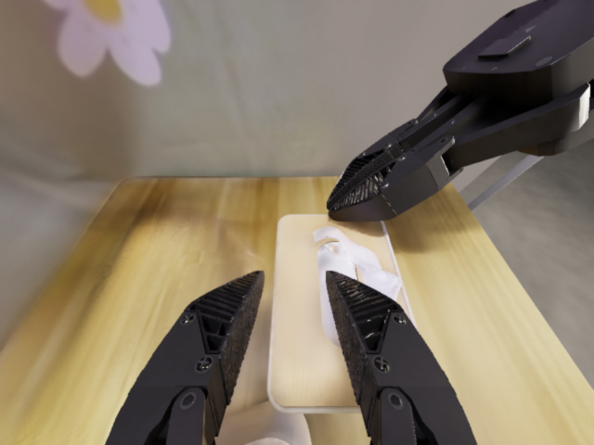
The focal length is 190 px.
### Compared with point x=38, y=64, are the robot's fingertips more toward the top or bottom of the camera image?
Bottom.

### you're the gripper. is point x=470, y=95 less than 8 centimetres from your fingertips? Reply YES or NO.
NO.

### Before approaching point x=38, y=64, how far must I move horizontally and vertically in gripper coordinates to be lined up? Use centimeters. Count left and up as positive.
(24.9, 16.8)

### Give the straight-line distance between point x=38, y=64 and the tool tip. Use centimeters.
31.6

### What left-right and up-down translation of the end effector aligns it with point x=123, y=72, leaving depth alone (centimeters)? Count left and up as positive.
(20.4, 17.9)

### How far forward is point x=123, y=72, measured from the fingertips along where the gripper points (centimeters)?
14.6

